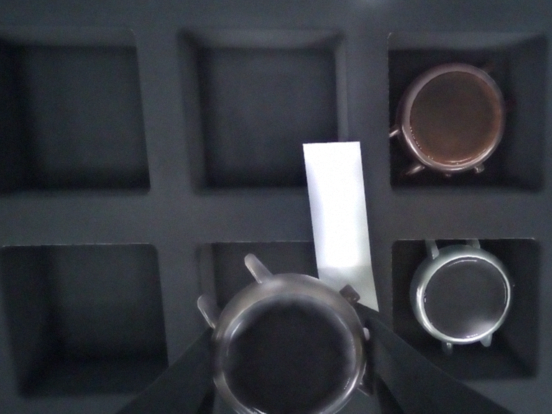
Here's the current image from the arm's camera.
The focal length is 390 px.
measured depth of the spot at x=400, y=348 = 3 inches.
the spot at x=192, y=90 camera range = 6 inches.
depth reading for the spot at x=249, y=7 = 5 inches.
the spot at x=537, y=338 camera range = 5 inches.
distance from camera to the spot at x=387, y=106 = 5 inches.
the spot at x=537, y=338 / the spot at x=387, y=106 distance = 4 inches.
